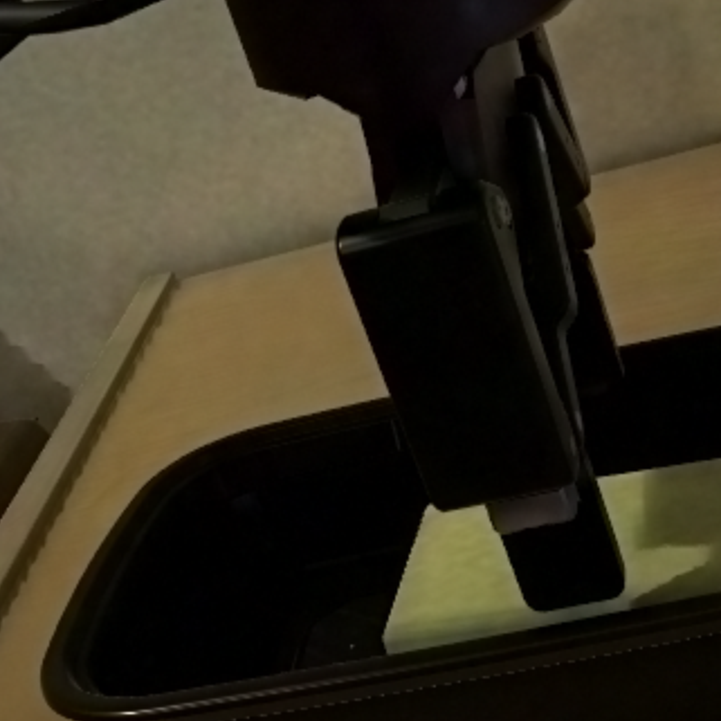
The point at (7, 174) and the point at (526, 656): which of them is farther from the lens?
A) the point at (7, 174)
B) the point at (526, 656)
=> A
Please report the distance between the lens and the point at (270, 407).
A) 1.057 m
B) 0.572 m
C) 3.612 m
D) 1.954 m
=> B
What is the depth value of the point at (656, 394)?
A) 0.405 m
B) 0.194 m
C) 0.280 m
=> A
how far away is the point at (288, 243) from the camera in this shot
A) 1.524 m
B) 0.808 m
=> B
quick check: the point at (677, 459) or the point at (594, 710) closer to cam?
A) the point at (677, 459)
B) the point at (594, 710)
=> B
